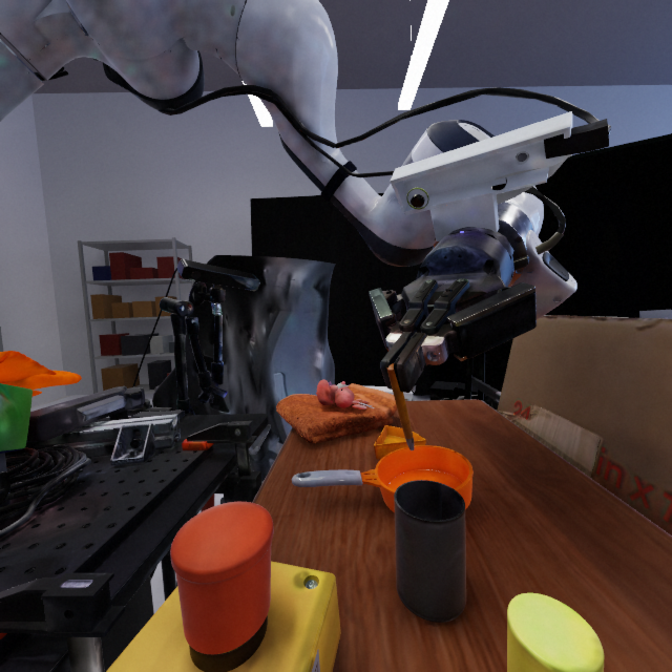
(1) Width of the dark gray cylindrical container seen at [432, 529] please.
Solution: 1.6 inches.
(2) Estimate how far the dark gray cylindrical container seen at [432, 529] lies from the pink plush toy seen at [345, 398] in the physical scene.
Solution: 12.6 inches.
